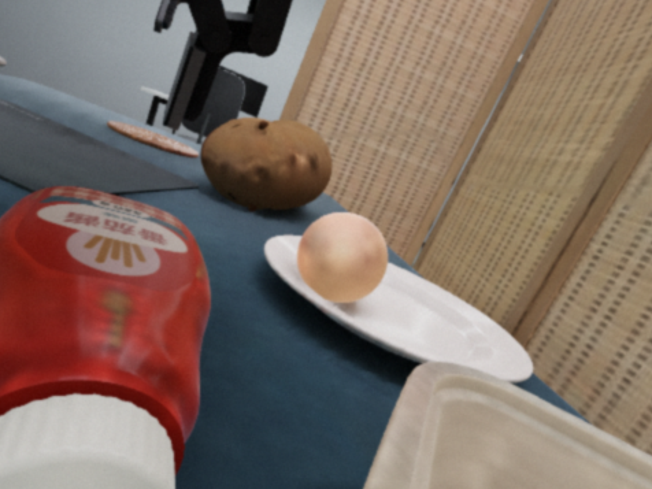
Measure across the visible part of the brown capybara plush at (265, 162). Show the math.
True size ≈ 9.9 cm
Edges: (265, 119), (265, 207)
Apparent size = 207 - 119 = 88 px
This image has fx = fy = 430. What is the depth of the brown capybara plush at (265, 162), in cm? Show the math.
Distance from the camera = focal length · true size / apparent size = 430 · 9.9 / 88 = 48.4 cm
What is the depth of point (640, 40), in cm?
68.4
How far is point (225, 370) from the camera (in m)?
0.179
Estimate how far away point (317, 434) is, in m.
0.162
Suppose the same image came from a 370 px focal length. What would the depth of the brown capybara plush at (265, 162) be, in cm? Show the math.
Distance from the camera = focal length · true size / apparent size = 370 · 9.9 / 88 = 41.6 cm
